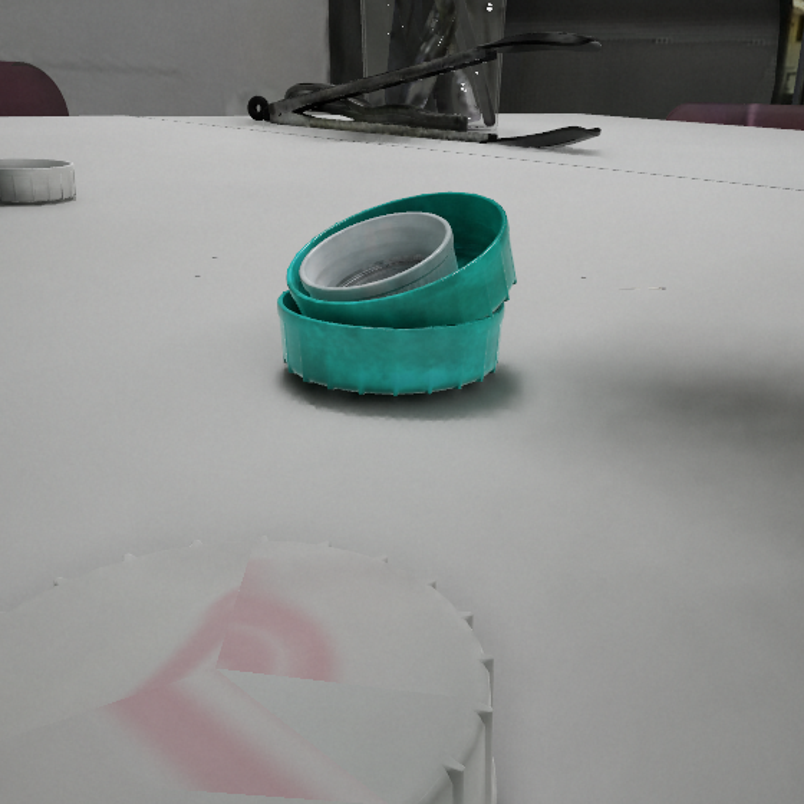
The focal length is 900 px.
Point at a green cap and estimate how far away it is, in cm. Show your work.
Pixel: (325, 343)
Edge pixels: (281, 340), (499, 351)
Size in the image = sqrt((499 - 281)^2 + (351 - 340)^2) = 218 px
Actual size ≈ 3.8 cm
Distance = focal length * actual size / size in the image = 900 * 3.8 / 218 = 15.7 cm
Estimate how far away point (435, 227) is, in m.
0.16
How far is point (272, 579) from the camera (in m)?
0.07
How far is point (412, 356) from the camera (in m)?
0.15
